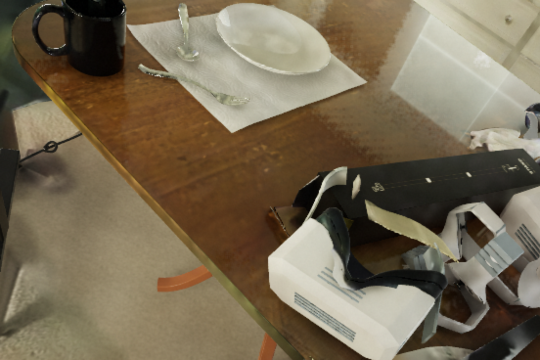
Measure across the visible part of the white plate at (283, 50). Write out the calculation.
True span ≈ 22.0 cm
Edges: (216, 20), (330, 58)
Span in pixels = √((330 − 216)² + (58 − 20)²) = 120 px
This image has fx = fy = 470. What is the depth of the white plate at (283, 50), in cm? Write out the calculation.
Distance = focal length × true span ÷ span in pixels = 470 × 22.0 ÷ 120 = 86.2 cm
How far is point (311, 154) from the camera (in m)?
0.758
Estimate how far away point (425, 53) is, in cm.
111.9
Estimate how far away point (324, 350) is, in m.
0.549
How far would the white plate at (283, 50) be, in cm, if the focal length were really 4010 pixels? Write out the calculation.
Distance = focal length × true span ÷ span in pixels = 4010 × 22.0 ÷ 120 = 735.2 cm
